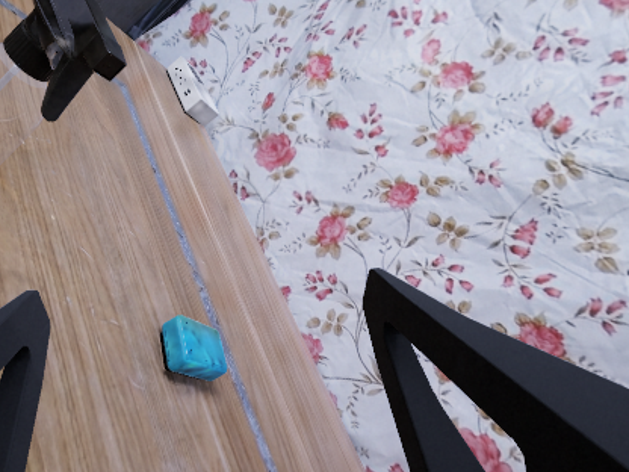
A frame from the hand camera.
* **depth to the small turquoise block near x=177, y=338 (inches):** 15.3
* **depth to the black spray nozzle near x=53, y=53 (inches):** 8.6
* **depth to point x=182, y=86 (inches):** 35.0
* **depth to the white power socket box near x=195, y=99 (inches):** 34.1
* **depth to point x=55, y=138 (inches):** 16.8
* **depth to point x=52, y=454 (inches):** 9.6
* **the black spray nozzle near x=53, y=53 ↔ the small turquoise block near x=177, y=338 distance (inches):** 10.3
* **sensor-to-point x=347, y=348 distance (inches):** 29.3
